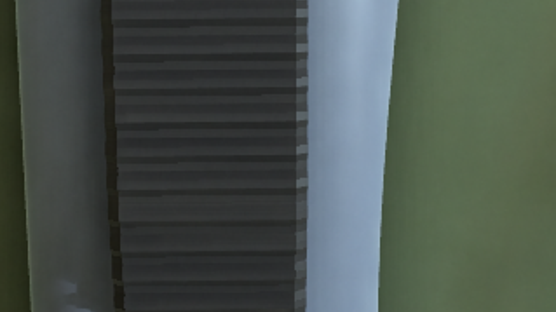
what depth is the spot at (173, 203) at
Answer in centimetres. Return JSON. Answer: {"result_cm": 6.1}
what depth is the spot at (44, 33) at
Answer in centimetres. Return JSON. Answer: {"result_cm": 6.3}
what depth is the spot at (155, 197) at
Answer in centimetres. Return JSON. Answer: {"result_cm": 6.1}
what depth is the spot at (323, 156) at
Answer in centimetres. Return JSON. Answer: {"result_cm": 6.5}
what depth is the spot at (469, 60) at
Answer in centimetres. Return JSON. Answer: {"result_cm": 8.7}
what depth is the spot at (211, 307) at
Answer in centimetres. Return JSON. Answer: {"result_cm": 6.4}
